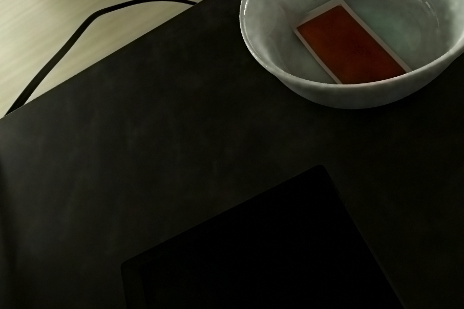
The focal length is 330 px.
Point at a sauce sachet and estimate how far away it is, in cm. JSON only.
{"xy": [365, 63], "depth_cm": 18.4}
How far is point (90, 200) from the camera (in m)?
0.225
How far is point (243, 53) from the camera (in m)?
0.236
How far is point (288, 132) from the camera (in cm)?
19.7
